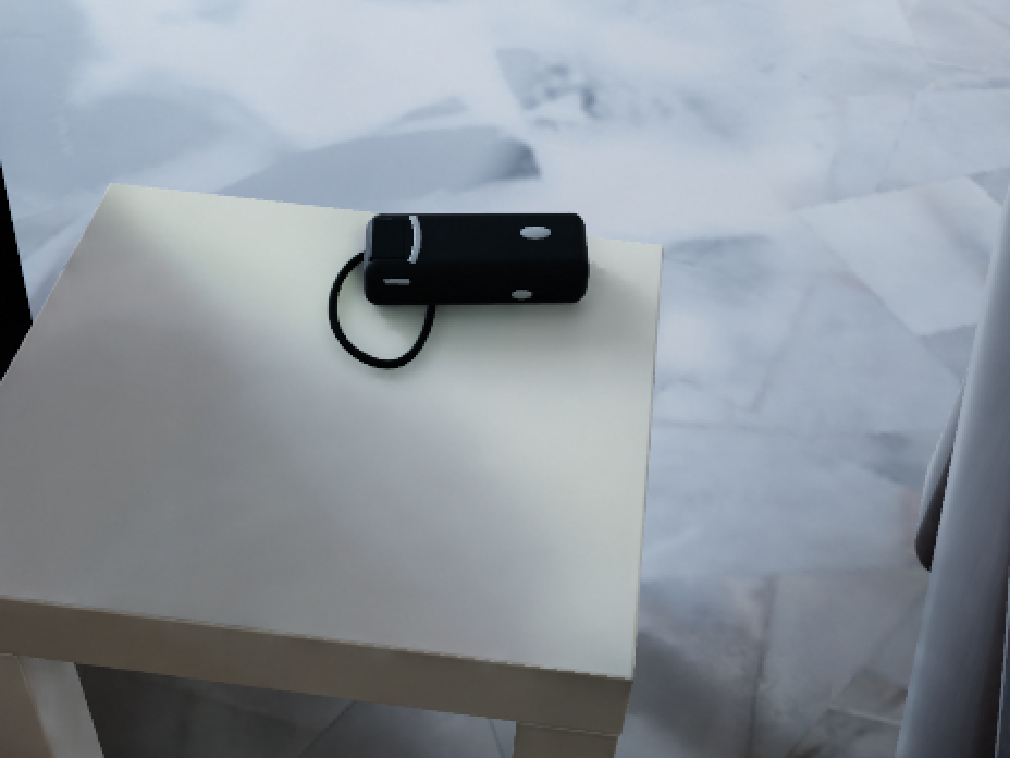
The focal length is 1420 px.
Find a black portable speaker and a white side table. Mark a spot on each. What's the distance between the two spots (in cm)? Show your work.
Black portable speaker: at (412, 260), depth: about 77.6 cm
White side table: at (482, 539), depth: about 68.0 cm
Offset across the image: about 15.0 cm
Depth offset = 77.6 - 68.0 = 9.6 cm
Straight-line distance = sqrt(offset across the image^2 + depth offset^2) = sqrt(15.0^2 + 9.6^2) = 17.8 cm
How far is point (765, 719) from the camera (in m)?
1.029
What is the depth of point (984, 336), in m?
0.817
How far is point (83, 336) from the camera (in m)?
0.772
